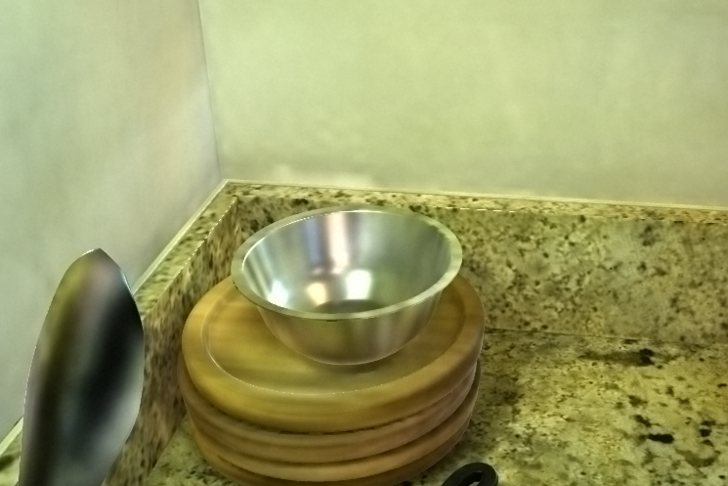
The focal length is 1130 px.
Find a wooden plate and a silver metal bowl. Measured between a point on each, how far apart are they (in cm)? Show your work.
Wooden plate: at (431, 417), depth ≈ 66.5 cm
Silver metal bowl: at (353, 279), depth ≈ 74.1 cm
Gap across the image ≈ 9.1 cm
Depth gap = 74.1 - 66.5 = 7.6 cm
Straight-line distance = √(gap across the image² + depth gap²) = √(9.1² + 7.6²) = 11.9 cm
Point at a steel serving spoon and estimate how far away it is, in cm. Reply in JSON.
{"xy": [73, 451], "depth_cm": 36.0}
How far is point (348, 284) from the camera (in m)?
0.740
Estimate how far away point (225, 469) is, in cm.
69.1
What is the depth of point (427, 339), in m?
0.700
